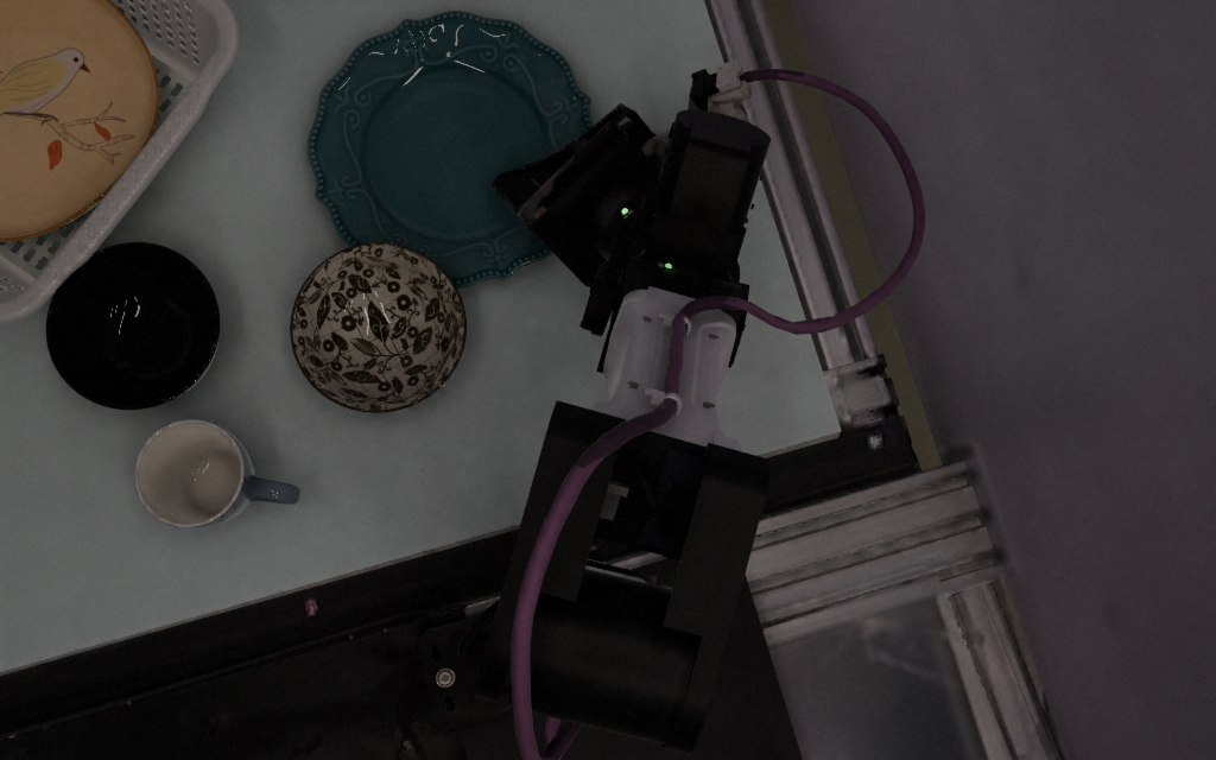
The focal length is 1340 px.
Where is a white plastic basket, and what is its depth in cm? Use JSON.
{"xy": [198, 89], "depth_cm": 87.4}
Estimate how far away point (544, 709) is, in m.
0.536
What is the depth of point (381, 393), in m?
0.933
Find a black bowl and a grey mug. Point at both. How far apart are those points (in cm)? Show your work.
Black bowl: pixel (158, 305), depth ≈ 94.7 cm
Grey mug: pixel (191, 463), depth ≈ 92.7 cm
Gap in the image plane ≈ 11.4 cm
Depth gap = 94.7 - 92.7 = 2.0 cm
Total distance = √(gap in the image plane² + depth gap²) = √(11.4² + 2.0²) = 11.6 cm
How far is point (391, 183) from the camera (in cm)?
97.3
